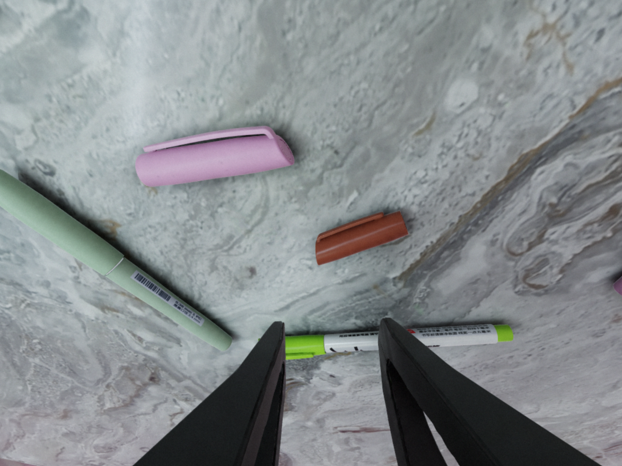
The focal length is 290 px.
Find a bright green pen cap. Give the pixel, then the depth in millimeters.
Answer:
[307, 350], 169 millimeters

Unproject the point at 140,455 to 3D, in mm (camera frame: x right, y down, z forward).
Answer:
(-192, 251, 326)

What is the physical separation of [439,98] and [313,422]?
0.847 feet

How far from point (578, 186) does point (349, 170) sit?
0.089 metres

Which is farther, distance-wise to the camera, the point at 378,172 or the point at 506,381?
the point at 506,381

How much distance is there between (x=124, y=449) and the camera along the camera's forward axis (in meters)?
0.320

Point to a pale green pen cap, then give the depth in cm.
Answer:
[40,211], 12.6 cm

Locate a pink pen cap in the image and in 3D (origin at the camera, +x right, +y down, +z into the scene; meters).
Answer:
(174,164), at (-0.050, -0.025, 0.108)

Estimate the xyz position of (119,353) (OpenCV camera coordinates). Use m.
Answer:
(-0.138, 0.087, 0.208)

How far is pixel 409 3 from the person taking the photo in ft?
0.288

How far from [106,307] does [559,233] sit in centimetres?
24.4

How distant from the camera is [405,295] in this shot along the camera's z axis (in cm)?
15.5

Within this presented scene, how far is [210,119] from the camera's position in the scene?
11.1cm

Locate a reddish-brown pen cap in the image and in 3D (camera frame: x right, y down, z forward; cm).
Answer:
[373,234], at (2.6, 0.1, 12.1)

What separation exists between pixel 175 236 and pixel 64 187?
0.052m

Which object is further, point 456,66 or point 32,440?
point 32,440

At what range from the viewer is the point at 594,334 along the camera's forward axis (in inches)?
6.34

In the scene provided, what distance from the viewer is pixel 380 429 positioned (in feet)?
0.805

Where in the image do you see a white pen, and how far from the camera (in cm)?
[487,335], 15.4 cm

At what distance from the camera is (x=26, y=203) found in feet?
0.405

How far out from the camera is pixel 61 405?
266mm

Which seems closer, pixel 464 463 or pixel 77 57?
pixel 464 463
